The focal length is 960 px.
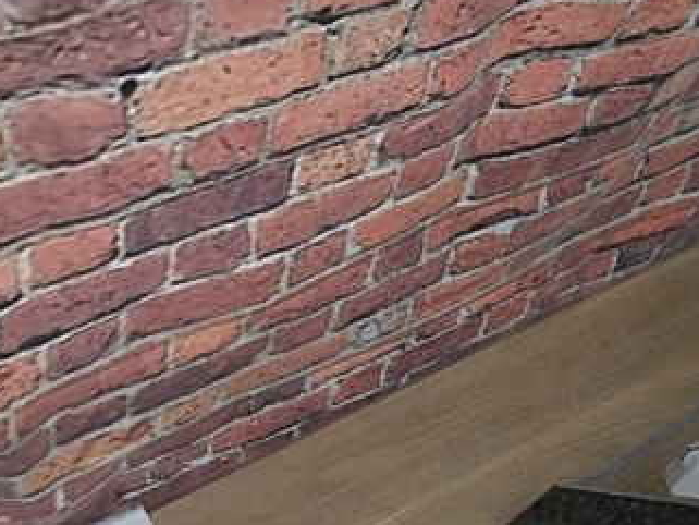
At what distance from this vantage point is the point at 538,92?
1197 mm

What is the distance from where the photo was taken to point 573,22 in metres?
1.143

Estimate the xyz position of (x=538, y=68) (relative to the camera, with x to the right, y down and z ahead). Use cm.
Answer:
(21.0, -21.9, 117.5)

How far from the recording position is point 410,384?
1.551 m

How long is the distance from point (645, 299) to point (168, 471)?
889mm

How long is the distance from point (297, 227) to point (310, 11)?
0.269m

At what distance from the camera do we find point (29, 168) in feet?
2.527

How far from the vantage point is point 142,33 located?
29.49 inches

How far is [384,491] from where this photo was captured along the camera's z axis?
1391mm

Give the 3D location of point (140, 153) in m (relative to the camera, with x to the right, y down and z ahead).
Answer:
(-0.185, -0.096, 0.835)

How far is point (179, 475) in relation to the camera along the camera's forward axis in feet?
4.338

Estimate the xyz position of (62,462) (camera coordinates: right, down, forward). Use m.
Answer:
(-0.345, 0.240, 1.101)

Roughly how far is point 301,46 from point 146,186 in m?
0.184

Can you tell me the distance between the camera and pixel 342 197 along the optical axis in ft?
3.520

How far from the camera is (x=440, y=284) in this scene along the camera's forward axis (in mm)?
1381
